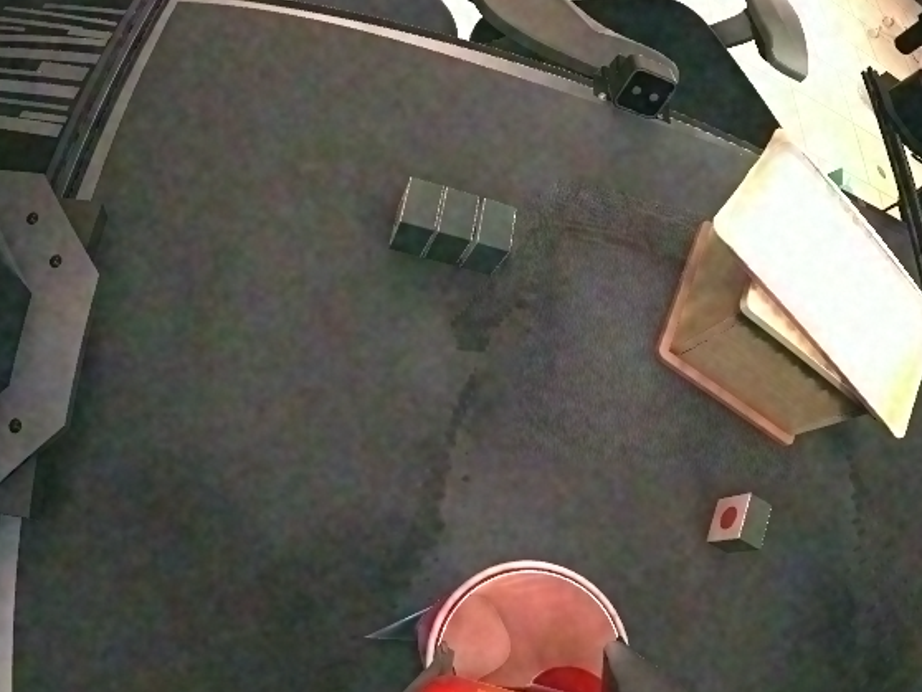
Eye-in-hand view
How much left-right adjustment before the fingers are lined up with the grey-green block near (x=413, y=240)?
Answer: 88 millimetres left
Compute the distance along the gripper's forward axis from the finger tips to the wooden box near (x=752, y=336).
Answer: 329 millimetres
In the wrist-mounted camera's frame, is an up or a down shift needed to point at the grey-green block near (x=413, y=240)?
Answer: up
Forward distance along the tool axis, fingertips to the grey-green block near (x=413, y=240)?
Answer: 325 millimetres
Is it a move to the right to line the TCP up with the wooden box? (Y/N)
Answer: Y
